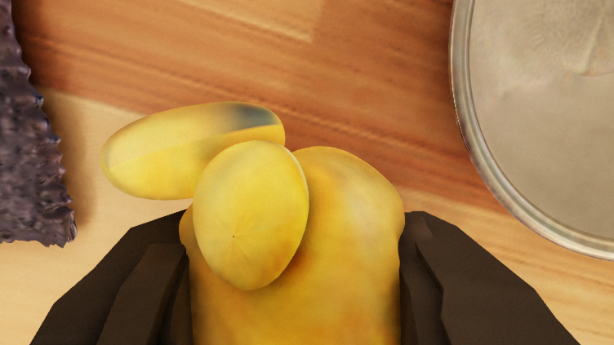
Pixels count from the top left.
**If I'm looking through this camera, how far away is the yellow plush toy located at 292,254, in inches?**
2.4 inches

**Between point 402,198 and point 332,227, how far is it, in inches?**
2.9 inches

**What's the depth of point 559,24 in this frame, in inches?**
4.7 inches

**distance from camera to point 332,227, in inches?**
2.6 inches

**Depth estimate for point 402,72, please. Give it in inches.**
4.9 inches

